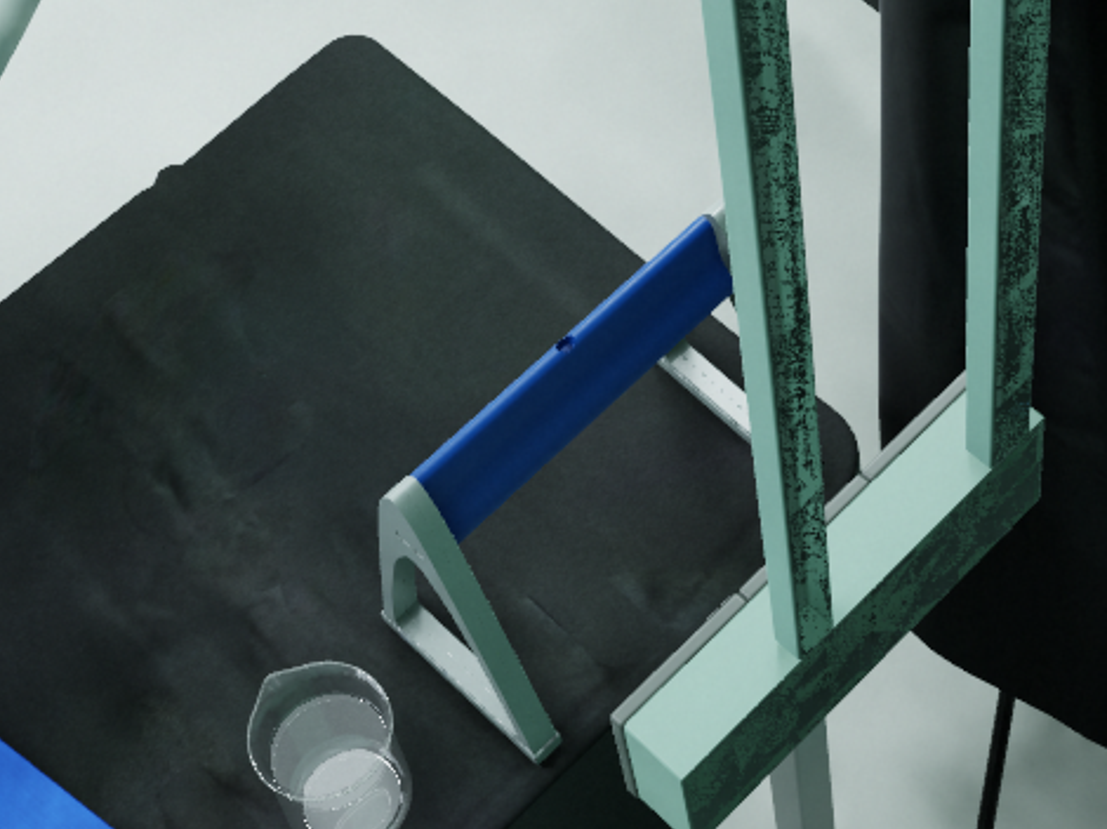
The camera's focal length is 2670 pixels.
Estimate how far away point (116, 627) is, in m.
1.878
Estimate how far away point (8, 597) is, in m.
1.899
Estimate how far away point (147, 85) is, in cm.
313.2
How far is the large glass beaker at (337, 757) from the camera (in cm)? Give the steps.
Real size ≈ 9.3 cm
Edge pixels: (261, 780), (397, 740)
Size in pixels = √((397 − 261)² + (780 − 740)²) = 142 px
Distance from the camera = focal length × real size ÷ size in pixels = 2670 × 9.3 ÷ 142 = 174.9 cm
